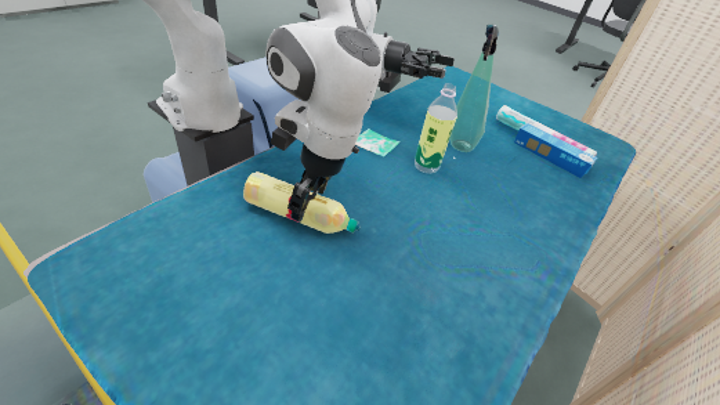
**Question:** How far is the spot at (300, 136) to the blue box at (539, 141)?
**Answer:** About 74.0 cm.

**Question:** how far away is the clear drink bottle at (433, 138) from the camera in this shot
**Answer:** I'd estimate 87.7 cm.

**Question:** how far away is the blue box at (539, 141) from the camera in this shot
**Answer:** Somewhere near 105.5 cm.

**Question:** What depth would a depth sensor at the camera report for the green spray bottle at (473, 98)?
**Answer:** About 94.2 cm from the camera.

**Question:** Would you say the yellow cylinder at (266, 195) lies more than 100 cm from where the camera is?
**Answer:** No.

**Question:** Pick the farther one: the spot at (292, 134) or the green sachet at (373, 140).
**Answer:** I'd go with the green sachet at (373, 140).

